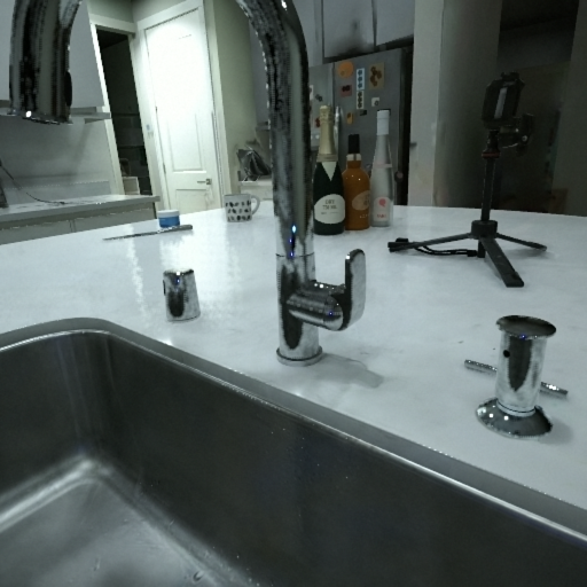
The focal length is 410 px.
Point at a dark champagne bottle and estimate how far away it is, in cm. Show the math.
Pixel: (327, 201)
Edge pixels: (328, 105), (328, 235)
Span in pixels = 235 - 105 = 130 px
Physical span ≈ 31.8 cm
Depth = focal length * physical span / span in pixels = 410 * 31.8 / 130 = 100.3 cm
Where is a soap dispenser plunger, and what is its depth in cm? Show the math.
Pixel: (525, 351)
Edge pixels: (506, 403), (528, 316)
Span in pixels = sqrt((528 - 506)^2 + (403 - 316)^2) = 90 px
Physical span ≈ 6.7 cm
Depth = focal length * physical span / span in pixels = 410 * 6.7 / 90 = 30.5 cm
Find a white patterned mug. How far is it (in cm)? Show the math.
Pixel: (242, 204)
Edge pixels: (241, 194), (241, 222)
Span in pixels = 222 - 194 = 28 px
Physical span ≈ 9.3 cm
Depth = focal length * physical span / span in pixels = 410 * 9.3 / 28 = 136.2 cm
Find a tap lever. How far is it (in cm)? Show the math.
Pixel: (347, 295)
Edge pixels: (337, 331), (362, 250)
Span in pixels = sqrt((362 - 337)^2 + (331 - 250)^2) = 85 px
Physical span ≈ 7.8 cm
Depth = focal length * physical span / span in pixels = 410 * 7.8 / 85 = 37.6 cm
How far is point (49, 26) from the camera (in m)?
0.315
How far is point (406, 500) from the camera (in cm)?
31.3
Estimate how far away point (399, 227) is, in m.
1.149
